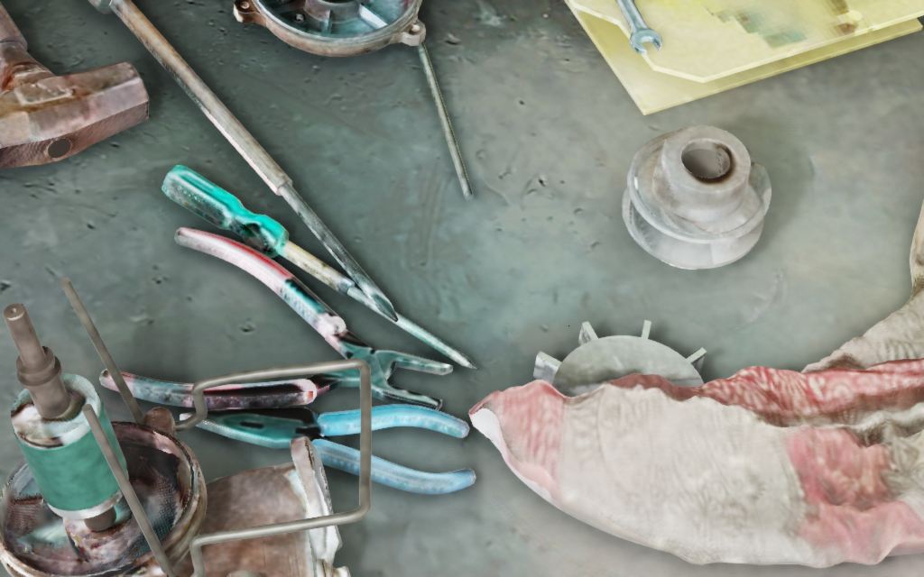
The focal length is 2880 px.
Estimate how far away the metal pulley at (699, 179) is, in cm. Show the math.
Physical size: about 8.7 cm
Edge pixels: (681, 268), (711, 126)
Apparent size = sqrt((711 - 681)^2 + (268 - 126)^2) = 145 px
Distance = focal length * physical size / apparent size = 2880 * 8.7 / 145 = 172.8 cm
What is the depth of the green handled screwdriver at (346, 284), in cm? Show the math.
Physical size: about 21.8 cm
Edge pixels: (166, 175), (472, 361)
Apparent size = sqrt((472 - 166)^2 + (361 - 175)^2) = 358 px
Distance = focal length * physical size / apparent size = 2880 * 21.8 / 358 = 175.4 cm
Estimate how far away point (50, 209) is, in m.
1.719
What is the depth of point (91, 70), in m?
1.741
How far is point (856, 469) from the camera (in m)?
1.637
